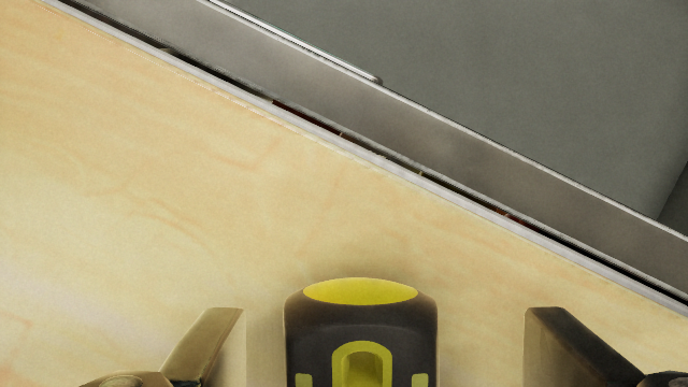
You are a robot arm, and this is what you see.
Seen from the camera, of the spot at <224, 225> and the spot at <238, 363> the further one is the spot at <224, 225>.
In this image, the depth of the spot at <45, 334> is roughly 144 mm.
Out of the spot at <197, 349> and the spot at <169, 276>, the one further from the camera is the spot at <169, 276>.
